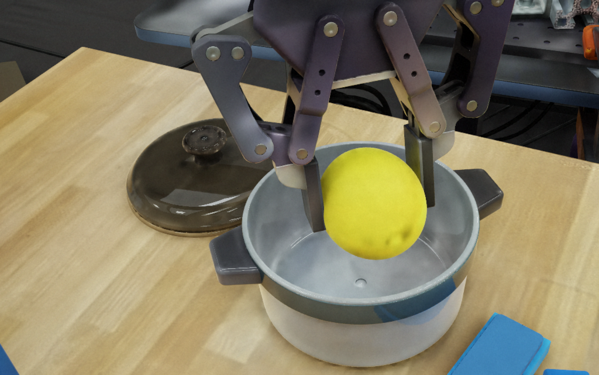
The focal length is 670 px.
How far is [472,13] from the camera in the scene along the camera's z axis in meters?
0.283

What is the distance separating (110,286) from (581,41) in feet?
1.393

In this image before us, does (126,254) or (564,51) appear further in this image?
(564,51)

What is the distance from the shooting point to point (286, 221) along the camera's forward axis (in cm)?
40.9

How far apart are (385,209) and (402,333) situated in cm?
7.2

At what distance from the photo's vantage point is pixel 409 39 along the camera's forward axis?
0.278 meters

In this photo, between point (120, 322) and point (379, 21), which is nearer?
point (379, 21)

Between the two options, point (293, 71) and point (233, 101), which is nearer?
point (233, 101)

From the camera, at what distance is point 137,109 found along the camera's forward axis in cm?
56.0

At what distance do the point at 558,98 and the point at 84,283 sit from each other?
1.259ft

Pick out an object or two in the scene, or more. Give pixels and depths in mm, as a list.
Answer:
- yellow toy lemon (369, 228): 298 mm

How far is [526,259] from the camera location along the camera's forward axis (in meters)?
0.398

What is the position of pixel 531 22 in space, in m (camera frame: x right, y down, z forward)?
(0.205, -0.146, 0.590)

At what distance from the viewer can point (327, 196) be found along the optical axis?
0.312 m

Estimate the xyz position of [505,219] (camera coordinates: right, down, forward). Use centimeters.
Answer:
(13.1, 2.0, 42.5)

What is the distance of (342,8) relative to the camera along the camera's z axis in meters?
0.272

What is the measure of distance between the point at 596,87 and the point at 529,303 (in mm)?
233

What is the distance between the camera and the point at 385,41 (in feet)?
0.907
